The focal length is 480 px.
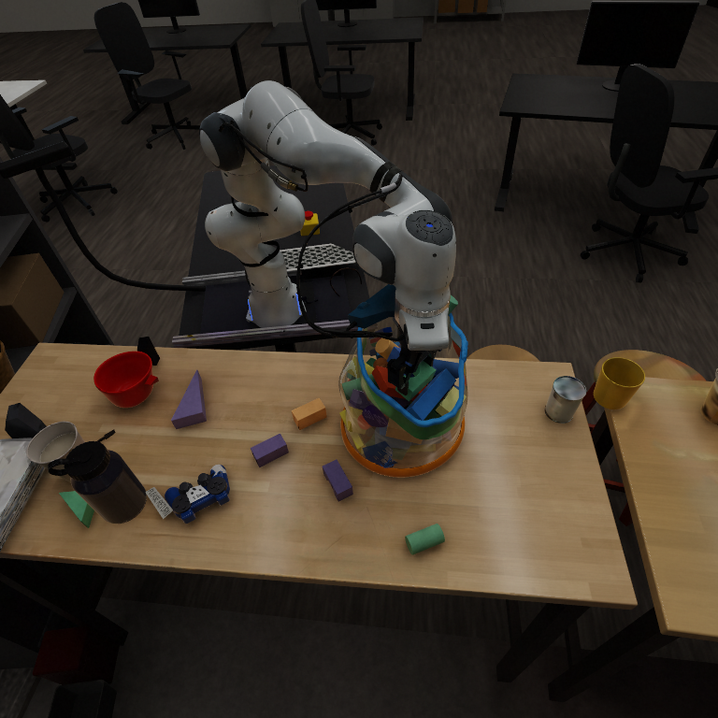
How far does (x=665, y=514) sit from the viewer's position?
991mm

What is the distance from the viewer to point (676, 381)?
1221mm

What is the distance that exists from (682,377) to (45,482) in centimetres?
189.2

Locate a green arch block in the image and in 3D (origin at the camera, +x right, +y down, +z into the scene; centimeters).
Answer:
(420,380), at (11.6, 4.2, 91.5)

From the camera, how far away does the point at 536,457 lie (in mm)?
1092

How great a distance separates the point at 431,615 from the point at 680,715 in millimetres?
823

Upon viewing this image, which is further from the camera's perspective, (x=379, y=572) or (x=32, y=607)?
(x=32, y=607)

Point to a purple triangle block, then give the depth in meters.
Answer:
(193, 399), 1.198 meters

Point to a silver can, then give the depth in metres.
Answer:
[560,411], 1.122 metres

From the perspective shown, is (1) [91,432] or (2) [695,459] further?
(1) [91,432]

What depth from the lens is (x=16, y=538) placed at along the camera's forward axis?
101.4 cm

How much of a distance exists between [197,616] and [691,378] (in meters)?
1.97

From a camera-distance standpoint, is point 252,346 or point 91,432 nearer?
point 91,432

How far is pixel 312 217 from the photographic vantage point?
179.0 cm

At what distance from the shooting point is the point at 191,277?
1.60 m

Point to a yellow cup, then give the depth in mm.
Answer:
[616,387], 1103 mm

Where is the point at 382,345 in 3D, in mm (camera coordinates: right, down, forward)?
(52, -30, 1052)

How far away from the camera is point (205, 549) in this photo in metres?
0.98

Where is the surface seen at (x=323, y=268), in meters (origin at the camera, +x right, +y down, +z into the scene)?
(-0.115, -0.297, 1.587)

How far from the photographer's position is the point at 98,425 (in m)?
1.20

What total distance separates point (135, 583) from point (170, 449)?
3.700 ft

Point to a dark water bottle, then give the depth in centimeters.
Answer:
(123, 498), 97.6 centimeters
